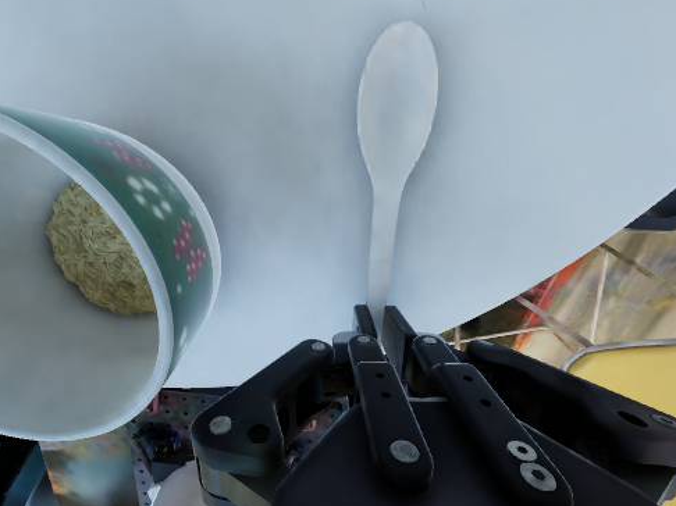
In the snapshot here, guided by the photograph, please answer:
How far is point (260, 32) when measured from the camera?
0.156 metres

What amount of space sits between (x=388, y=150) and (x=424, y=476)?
12.6cm

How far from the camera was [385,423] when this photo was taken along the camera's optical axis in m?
0.073

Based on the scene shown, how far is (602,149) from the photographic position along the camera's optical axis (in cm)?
17.8

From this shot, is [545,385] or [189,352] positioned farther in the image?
[189,352]

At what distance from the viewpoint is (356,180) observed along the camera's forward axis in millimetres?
175

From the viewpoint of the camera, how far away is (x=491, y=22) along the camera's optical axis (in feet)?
0.528

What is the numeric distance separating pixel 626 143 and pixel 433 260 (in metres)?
0.103

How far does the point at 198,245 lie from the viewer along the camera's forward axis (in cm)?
12.1

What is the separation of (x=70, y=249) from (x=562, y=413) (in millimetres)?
234

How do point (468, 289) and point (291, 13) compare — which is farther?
point (468, 289)

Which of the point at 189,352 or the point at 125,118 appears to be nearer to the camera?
the point at 125,118

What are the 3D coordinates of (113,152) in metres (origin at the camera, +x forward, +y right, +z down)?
(0.102, -0.075, -0.032)

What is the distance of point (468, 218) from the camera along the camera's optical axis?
0.183 m

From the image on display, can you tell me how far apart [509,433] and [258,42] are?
7.03 inches

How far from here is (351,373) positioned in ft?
0.380

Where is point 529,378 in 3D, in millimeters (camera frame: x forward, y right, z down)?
(113, 65, 46)
